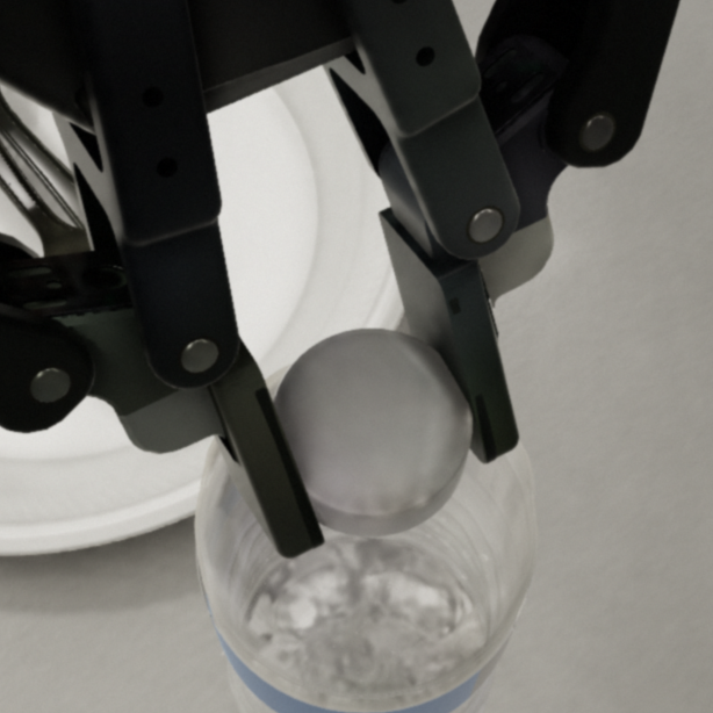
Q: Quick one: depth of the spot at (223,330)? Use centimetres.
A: 20.3
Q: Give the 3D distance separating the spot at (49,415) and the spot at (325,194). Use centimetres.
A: 28.9
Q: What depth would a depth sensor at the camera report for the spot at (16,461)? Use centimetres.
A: 45.1
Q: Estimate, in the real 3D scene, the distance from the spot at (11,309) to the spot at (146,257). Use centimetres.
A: 1.7
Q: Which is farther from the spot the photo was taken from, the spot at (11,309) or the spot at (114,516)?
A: spot at (114,516)
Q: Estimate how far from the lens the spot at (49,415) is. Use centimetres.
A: 19.9
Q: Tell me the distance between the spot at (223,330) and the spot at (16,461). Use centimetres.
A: 26.2
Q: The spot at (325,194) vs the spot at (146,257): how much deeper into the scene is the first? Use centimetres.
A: 28.9
